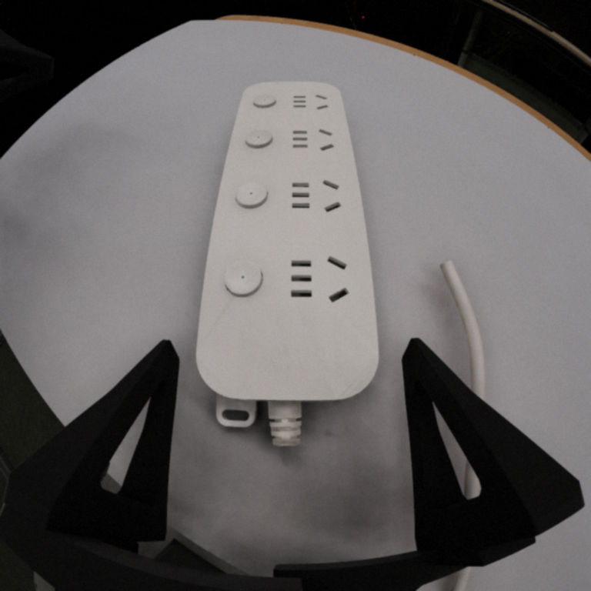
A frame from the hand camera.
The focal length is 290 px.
**Quick one: fingertip distance to the white power strip at column 287, row 239? No need to be exact.**
Estimated at 5 centimeters.

**distance left right from fingers to the surface at column 545, row 302? No need to be exact.**
About 17 centimeters to the right.

**Is the gripper lined up with the surface at column 354, row 216 to within 2 centimeters? Reply YES or NO.**
NO

